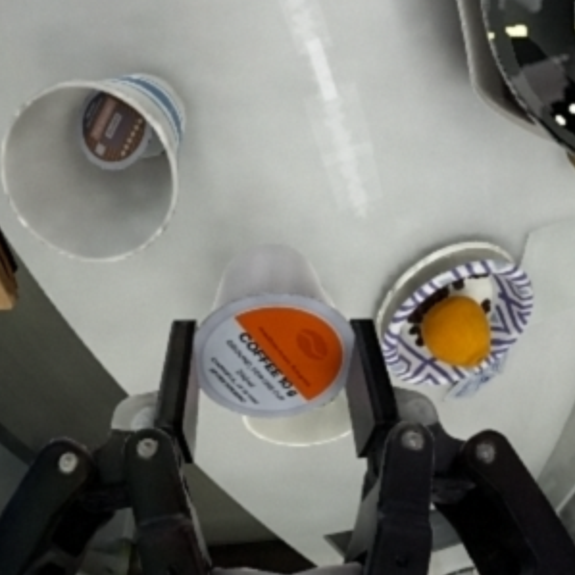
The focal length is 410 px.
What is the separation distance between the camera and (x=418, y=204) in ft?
0.99

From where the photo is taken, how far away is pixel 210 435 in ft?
1.57

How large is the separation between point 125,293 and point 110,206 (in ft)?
0.46

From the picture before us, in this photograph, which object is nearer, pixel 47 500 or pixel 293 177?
pixel 47 500

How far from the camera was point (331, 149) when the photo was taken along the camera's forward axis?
0.884ft

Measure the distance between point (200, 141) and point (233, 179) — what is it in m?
0.04

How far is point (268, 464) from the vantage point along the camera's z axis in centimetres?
53.5

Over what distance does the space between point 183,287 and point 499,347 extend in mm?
308

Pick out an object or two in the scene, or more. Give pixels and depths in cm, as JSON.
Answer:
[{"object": "orange", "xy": [452, 333], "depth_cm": 32.0}, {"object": "coffee pod", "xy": [275, 327], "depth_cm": 11.2}]

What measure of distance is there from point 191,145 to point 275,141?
58mm

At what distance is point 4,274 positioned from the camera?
436mm

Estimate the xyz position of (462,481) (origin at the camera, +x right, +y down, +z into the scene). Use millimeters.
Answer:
(43, 48, 86)

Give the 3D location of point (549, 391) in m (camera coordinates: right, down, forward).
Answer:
(0.388, 0.163, 0.507)

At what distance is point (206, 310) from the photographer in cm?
35.1

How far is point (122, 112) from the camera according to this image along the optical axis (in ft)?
0.62

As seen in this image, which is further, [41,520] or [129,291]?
[129,291]

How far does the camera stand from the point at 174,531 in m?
0.07

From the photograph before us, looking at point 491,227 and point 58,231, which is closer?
point 58,231
